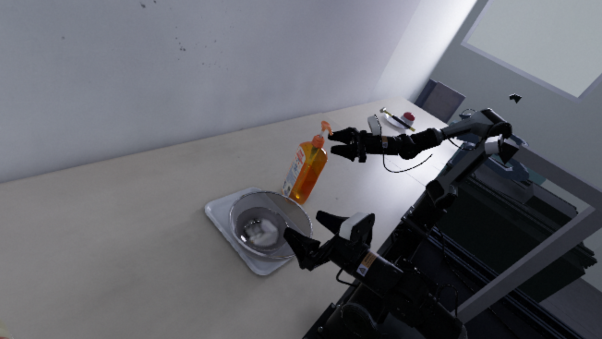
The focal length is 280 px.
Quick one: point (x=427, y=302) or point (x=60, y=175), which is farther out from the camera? point (x=60, y=175)
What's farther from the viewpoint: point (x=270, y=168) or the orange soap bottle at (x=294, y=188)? point (x=270, y=168)
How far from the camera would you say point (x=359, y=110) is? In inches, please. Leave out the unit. 73.2
